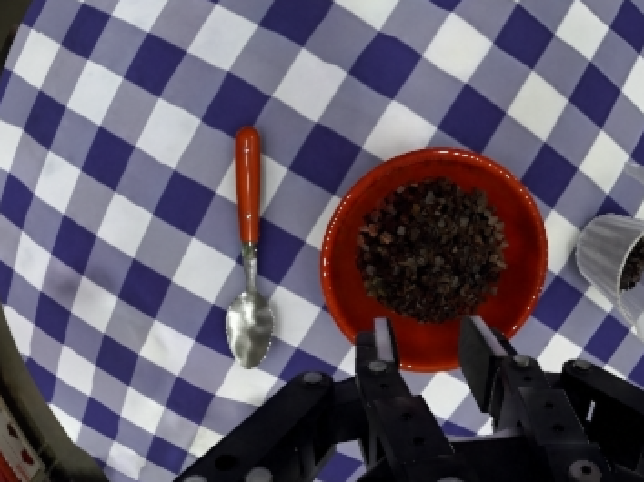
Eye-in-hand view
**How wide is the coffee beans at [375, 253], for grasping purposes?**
115 millimeters

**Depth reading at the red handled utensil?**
353 millimeters

